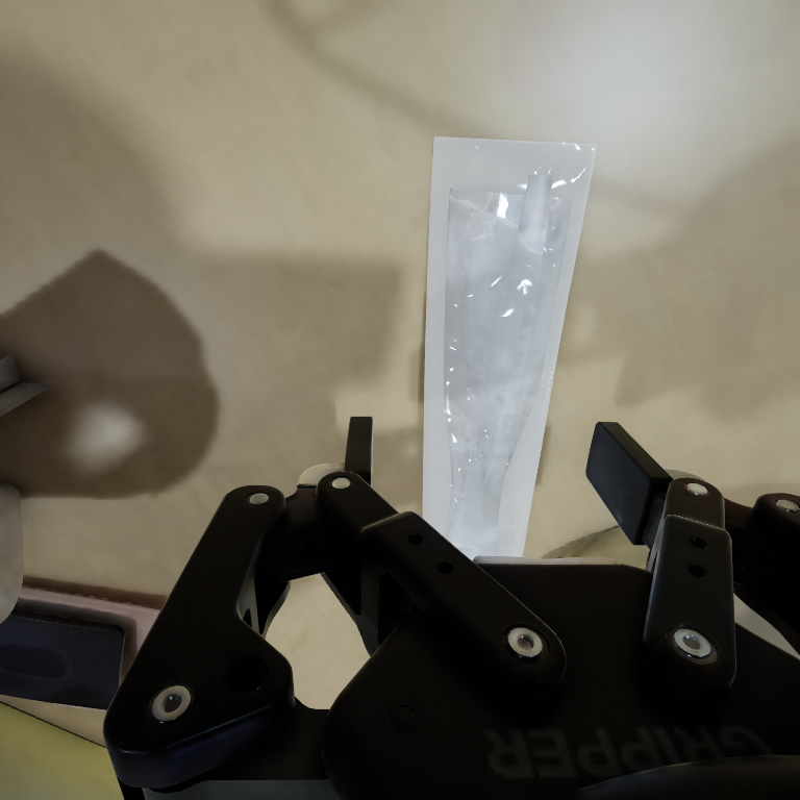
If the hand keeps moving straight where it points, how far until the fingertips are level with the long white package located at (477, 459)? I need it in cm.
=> 0.6 centimeters.
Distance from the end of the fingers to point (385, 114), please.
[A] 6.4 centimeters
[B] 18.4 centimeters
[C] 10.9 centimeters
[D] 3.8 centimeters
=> C
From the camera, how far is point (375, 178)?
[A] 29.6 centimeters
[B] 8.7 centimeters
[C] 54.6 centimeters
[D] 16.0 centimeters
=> D
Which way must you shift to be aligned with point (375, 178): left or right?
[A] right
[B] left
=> B
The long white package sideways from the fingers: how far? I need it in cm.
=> Right by 0.2 centimeters.
